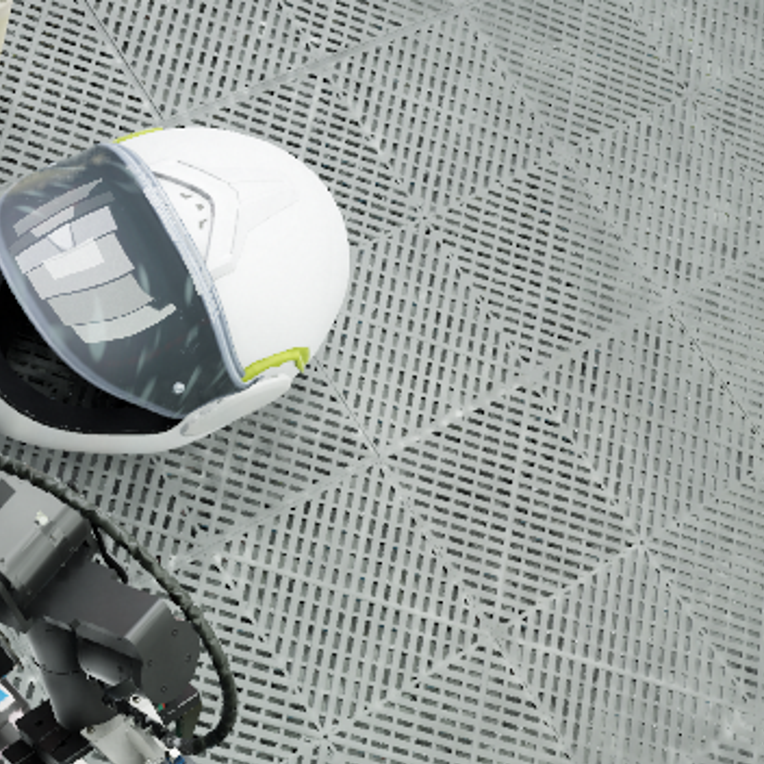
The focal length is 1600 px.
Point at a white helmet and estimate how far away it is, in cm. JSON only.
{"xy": [218, 296], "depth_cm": 128.0}
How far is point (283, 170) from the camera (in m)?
1.353
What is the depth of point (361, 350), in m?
1.569
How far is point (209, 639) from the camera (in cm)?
94.4
